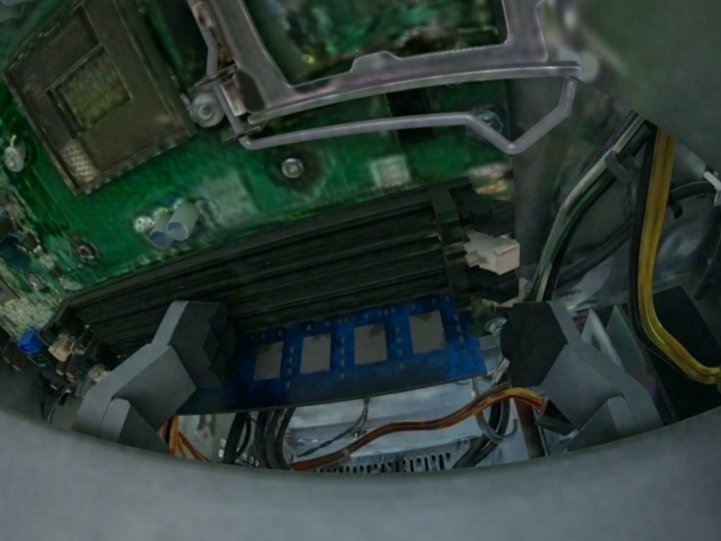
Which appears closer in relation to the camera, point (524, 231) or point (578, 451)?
point (578, 451)

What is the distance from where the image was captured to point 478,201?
0.07 meters

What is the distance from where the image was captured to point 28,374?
140 millimetres

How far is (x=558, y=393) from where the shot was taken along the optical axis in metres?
0.08

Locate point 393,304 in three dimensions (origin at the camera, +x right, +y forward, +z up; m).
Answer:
(0.009, 0.100, -0.009)

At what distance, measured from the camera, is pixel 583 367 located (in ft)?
0.23

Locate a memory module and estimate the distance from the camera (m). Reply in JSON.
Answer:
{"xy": [399, 336], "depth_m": 0.092}

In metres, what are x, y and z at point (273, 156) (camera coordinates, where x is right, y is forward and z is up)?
(-0.019, 0.076, 0.025)

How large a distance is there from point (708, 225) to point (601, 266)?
2.35 inches

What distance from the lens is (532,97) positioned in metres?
0.07

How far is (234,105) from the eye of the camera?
62mm

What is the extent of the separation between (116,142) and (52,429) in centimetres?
6.4

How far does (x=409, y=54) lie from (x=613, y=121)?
6.3cm

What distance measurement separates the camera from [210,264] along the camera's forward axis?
8.9cm

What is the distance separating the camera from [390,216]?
0.278 feet

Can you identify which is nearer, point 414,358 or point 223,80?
point 223,80

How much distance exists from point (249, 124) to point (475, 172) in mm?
52

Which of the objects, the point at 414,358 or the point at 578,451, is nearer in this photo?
the point at 578,451
